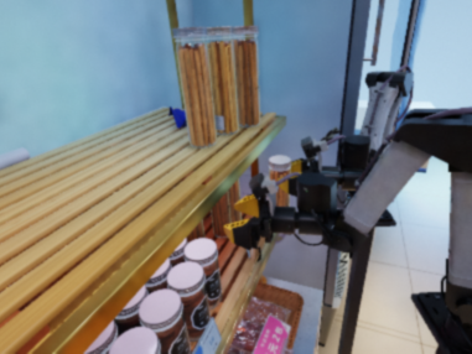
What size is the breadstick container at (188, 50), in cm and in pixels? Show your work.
Physical size: about 18.6 cm
Edges: (190, 37), (204, 148)
Apparent size = sqrt((204 - 190)^2 + (148 - 37)^2) = 112 px
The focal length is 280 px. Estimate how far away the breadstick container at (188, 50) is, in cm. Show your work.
Depth = focal length * physical size / apparent size = 280 * 18.6 / 112 = 46.5 cm
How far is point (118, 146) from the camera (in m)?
0.570
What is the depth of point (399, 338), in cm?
160.6
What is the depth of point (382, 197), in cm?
46.5
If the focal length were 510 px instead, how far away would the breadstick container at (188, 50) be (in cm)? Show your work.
Depth = focal length * physical size / apparent size = 510 * 18.6 / 112 = 84.7 cm
